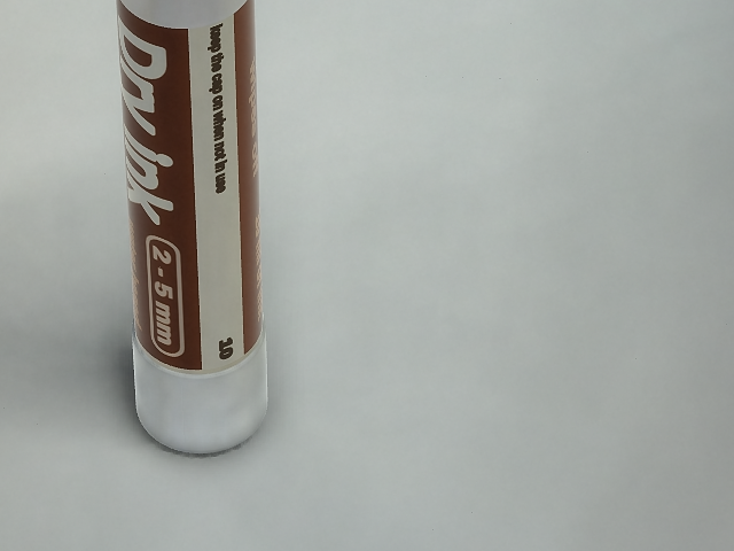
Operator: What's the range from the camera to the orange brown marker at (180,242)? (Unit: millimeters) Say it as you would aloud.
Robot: Six hundred six millimetres.
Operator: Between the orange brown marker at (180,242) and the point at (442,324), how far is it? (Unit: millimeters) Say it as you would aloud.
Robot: Sixty millimetres.
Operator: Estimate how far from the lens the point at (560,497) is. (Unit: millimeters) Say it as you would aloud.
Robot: Six hundred thirty-three millimetres.
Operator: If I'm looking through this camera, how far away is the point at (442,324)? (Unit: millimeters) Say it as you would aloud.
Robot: Six hundred fifty-three millimetres.
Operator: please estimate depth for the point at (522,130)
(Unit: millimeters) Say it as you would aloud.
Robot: Six hundred seventy-eight millimetres.
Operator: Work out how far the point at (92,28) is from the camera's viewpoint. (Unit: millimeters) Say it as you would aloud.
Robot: Six hundred ninety-one millimetres.
